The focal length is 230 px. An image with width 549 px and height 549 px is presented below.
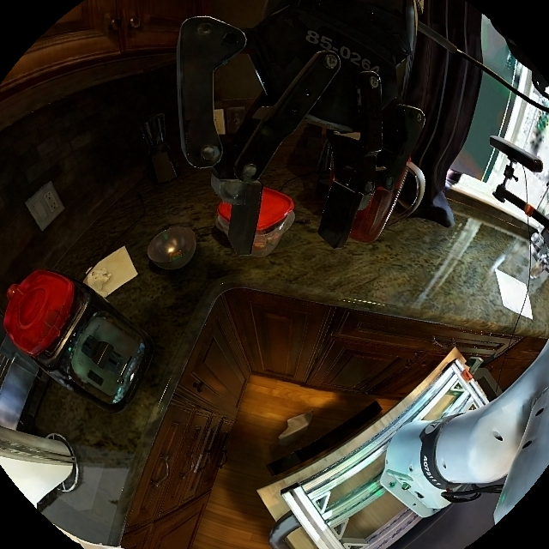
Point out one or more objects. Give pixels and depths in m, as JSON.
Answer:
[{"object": "red lid", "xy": [26, 311], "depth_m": 0.214}, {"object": "door", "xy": [346, 364], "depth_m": 0.760}]

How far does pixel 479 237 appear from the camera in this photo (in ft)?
2.02

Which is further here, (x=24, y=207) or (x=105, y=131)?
(x=105, y=131)

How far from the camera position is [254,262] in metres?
0.53

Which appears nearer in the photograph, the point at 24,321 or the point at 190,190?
the point at 24,321

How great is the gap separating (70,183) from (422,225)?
3.980ft

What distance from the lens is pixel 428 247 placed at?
56.8 centimetres

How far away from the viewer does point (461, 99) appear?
0.42 meters

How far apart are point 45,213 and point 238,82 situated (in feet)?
2.74

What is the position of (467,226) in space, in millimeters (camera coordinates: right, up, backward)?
(738, 182, -652)

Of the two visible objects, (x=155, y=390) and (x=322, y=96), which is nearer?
(x=322, y=96)

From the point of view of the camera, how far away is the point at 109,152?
660 mm

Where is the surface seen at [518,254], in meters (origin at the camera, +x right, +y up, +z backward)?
(1.012, 0.084, -0.564)

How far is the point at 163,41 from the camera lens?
32.0cm

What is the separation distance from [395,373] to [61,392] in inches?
40.64

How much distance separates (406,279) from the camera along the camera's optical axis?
0.49 m

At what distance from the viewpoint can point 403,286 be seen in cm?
47.8

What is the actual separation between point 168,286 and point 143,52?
0.60 metres
